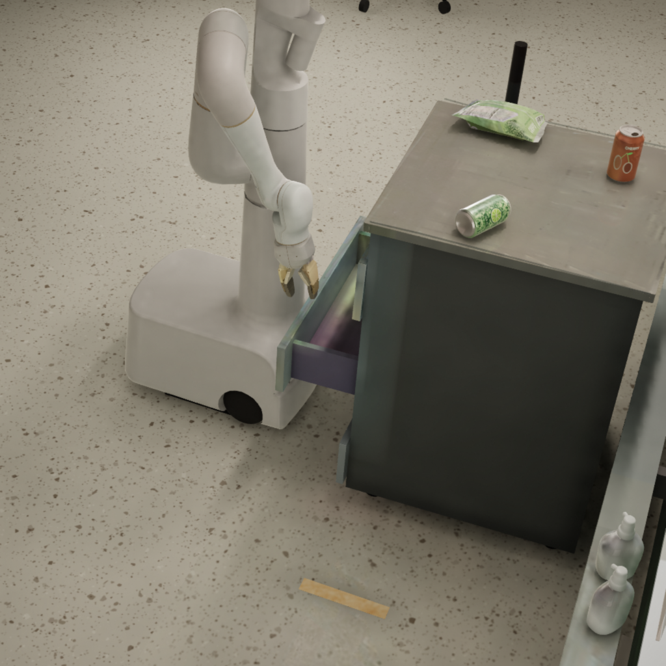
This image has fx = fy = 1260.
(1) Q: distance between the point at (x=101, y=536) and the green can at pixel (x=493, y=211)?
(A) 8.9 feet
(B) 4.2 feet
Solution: (B)
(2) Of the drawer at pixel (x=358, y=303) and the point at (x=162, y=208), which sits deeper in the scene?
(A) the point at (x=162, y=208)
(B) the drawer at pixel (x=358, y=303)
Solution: (A)
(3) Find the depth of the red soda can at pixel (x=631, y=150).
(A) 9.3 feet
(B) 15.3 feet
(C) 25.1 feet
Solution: (A)
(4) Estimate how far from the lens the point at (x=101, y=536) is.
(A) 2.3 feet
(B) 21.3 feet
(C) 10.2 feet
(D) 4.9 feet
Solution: (C)
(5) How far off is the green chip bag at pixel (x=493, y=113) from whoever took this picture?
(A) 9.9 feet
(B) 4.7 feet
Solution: (A)
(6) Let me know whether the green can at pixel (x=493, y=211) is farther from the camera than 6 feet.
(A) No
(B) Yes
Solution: (B)
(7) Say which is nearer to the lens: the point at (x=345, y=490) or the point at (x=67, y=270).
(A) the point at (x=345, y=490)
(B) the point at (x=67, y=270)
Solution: (A)
